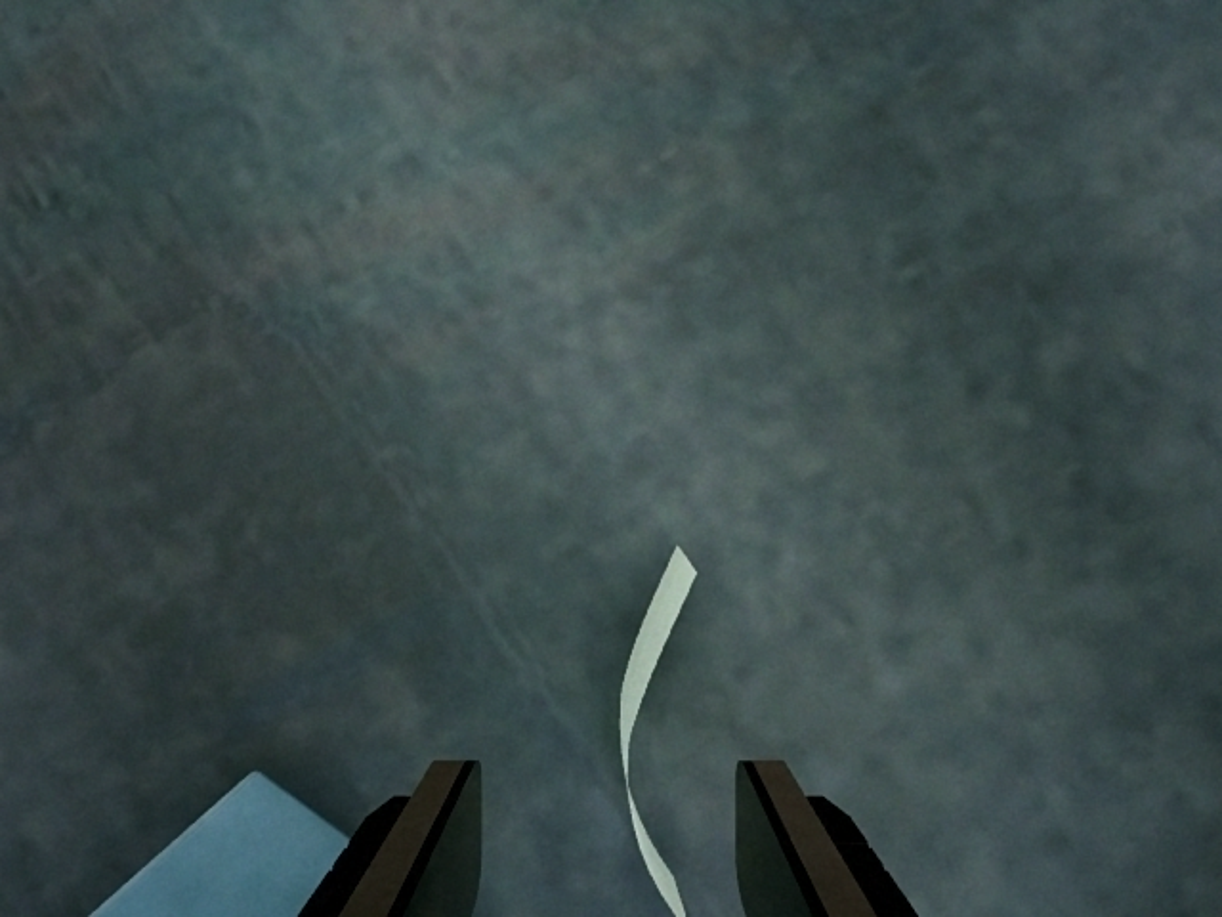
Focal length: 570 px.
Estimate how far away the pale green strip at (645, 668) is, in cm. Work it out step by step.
Real span ≈ 4.1 cm
Edge pixels: (620, 747), (683, 553)
Span in pixels = √((683 − 620)² + (747 − 553)²) = 204 px
Distance from the camera = focal length × real span ÷ span in pixels = 570 × 4.1 ÷ 204 = 11.5 cm
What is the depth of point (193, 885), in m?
0.096
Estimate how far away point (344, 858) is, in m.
0.073
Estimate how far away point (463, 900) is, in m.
0.081
